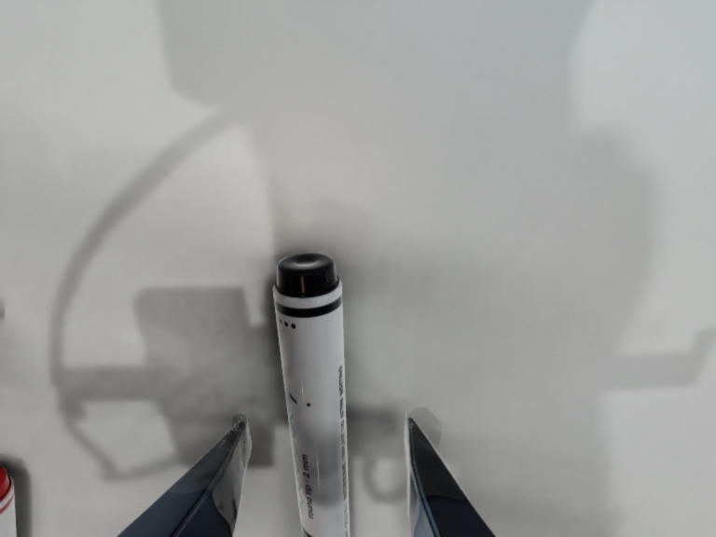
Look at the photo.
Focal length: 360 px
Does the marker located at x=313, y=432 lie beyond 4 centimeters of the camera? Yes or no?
yes
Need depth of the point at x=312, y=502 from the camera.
9.8 centimeters
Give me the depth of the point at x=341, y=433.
9.3 centimeters
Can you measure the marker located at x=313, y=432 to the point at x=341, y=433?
0.9 centimeters
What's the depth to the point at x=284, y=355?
8.3 centimeters
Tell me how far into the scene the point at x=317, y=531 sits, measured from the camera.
10.2 centimeters
